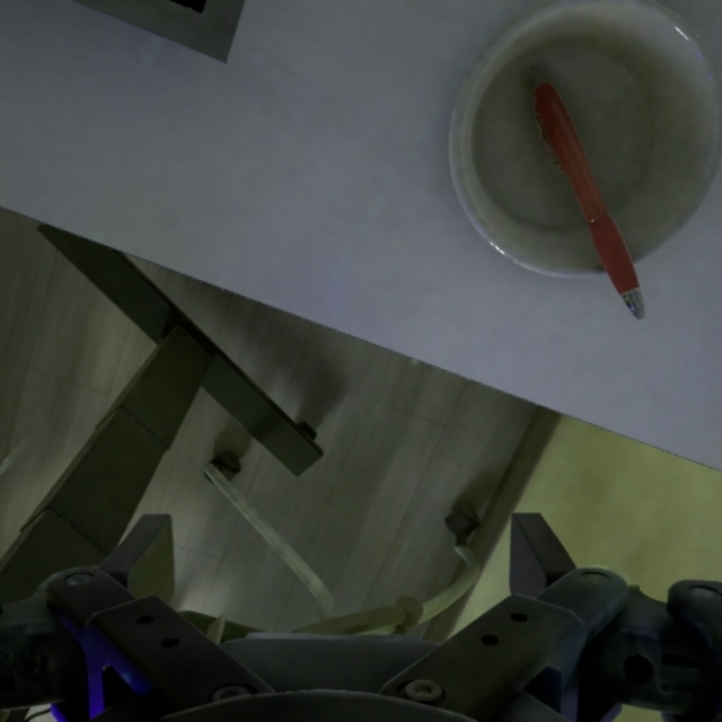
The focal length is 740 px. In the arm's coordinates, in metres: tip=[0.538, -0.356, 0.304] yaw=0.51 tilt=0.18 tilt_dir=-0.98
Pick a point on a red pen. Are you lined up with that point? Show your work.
Red pen: at (569, 160)
Spot straight below the gripper: (346, 305)
Gap right in the image ≈ 0.110 m
Gap up in the image ≈ 0.086 m
Image right, in the arm's axes = (cos(yaw), sin(yaw)) = (cos(0.51), sin(0.51)) = (0.873, 0.488)
Image up, in the arm's axes = (-sin(yaw), cos(yaw)) = (-0.488, 0.873)
Move = gap right × image right + gap up × image up = 0.110 × (0.873, 0.488) + 0.086 × (-0.488, 0.873) = (0.054, 0.129) m
Goal = tip + move = (0.538, -0.356) + (0.054, 0.129) = (0.592, -0.227) m
Length of the move = √(0.054² + 0.129²) = 0.140 m
Lined up (within 0.02 m)? 0.140 ≥ 0.02, so no
